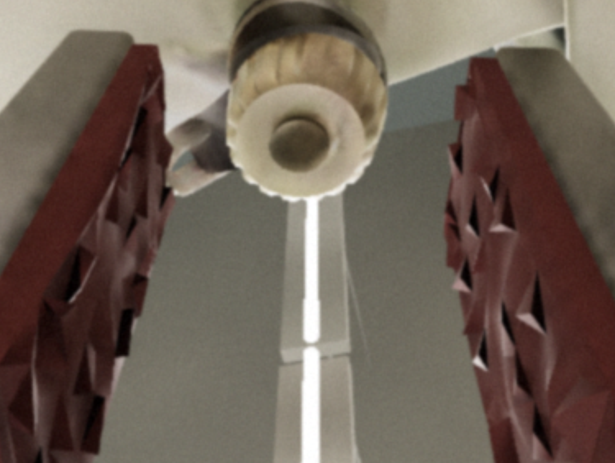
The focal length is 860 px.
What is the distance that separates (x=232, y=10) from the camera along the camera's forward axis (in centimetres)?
9.2

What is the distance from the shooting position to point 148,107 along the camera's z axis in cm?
6.2

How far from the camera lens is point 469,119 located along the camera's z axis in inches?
2.60

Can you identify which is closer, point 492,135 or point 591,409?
point 591,409

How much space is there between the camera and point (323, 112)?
77 millimetres

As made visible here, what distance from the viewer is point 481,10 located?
0.095 m

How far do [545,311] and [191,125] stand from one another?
5.8 cm

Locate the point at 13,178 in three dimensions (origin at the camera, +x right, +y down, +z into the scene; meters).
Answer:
(-0.016, -0.003, 0.047)

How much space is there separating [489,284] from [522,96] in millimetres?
14

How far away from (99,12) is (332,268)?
6.261ft

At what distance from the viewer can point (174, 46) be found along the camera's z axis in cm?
9.7

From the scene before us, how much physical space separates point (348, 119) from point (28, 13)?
0.042 metres

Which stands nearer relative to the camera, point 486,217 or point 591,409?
point 591,409

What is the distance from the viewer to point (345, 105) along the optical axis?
3.00 inches

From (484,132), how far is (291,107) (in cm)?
2.2

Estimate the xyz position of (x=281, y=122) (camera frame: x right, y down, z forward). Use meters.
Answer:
(-0.002, -0.010, 0.077)

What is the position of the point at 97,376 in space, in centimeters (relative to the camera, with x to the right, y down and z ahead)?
(-1.3, 0.9, 5.3)

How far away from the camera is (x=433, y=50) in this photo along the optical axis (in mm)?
97

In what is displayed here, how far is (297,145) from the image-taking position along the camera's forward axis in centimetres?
7.8
